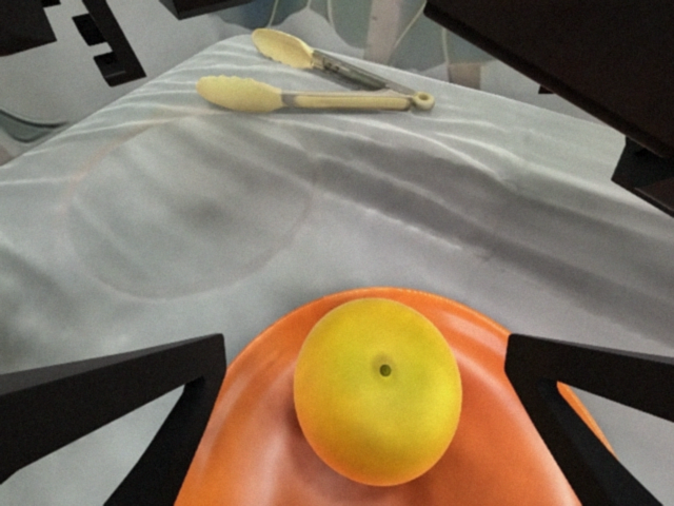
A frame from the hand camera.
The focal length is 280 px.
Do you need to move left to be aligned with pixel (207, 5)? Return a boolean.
true
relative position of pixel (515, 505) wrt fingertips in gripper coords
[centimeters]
7.3 cm to the right, 8.9 cm down, 1.7 cm forward
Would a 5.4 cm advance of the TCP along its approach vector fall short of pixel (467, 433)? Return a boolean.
false
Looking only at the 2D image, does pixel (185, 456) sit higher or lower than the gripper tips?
lower
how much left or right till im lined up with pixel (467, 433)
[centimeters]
5.7 cm to the right
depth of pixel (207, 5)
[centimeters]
10.4 cm
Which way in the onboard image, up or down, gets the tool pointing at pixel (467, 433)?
down
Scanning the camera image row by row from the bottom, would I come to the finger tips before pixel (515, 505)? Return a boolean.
false
